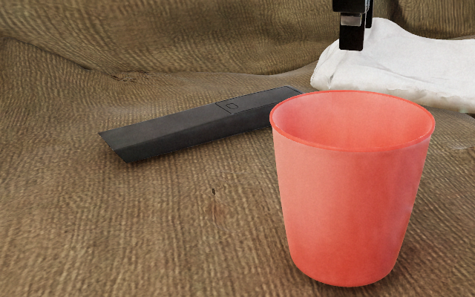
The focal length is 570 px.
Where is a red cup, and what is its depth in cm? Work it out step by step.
Position in the image: (365, 136)
Endpoints: (352, 90), (352, 286)
Size in pixels = 286 - 90 = 196 px
Real size: about 10.3 cm
Distance from the camera = focal length * real size / size in pixels = 570 * 10.3 / 196 = 30.0 cm
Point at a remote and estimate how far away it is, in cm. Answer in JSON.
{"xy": [211, 119], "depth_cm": 45.6}
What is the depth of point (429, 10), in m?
0.715
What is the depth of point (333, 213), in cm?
25.8
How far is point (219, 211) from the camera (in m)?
0.361
